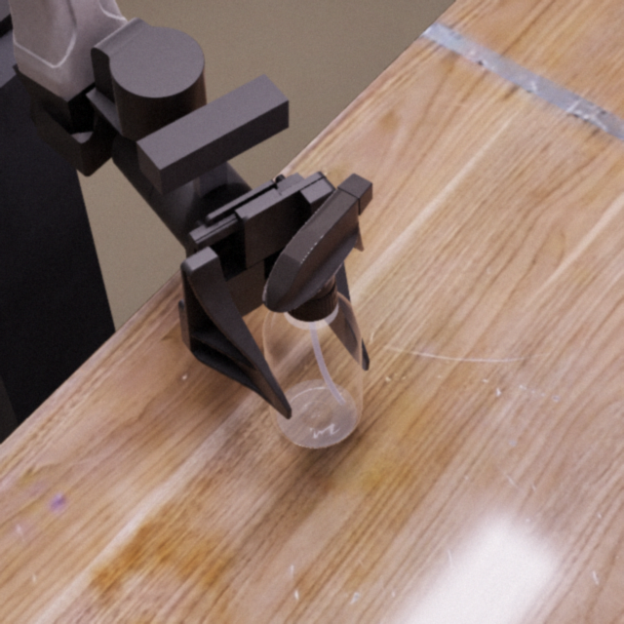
### For this image, determine the depth of the black sprayer at <316, 258>. Reply in plain English.
The depth is 86.9 cm.

### Of the two, the clear spray bottle at <329, 385> and the point at <387, 293>, which is closest to the camera? Reply in plain English.
The clear spray bottle at <329, 385> sits closer.

### How far is the clear spray bottle at <329, 385> from the black sprayer at <316, 258>? Reply in plain English.
They're about 9.9 cm apart.

### Distance, the point at <387, 293> to the point at <577, 68>? Reply in plain English.
Roughly 26.2 cm in a straight line.

### Find the distance between the point at <97, 322> and the camera. Reply in plain English.
It's 151.4 cm away.

### Report the depth value at the point at <568, 453>. Reply in plain English.
It's roughly 99.8 cm from the lens.

